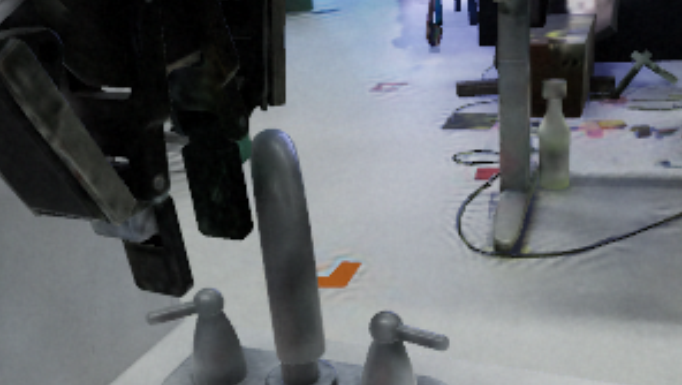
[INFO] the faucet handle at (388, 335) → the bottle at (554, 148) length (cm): 160
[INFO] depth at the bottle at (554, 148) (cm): 185
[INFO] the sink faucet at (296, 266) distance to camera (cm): 27
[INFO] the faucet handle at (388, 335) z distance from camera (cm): 35
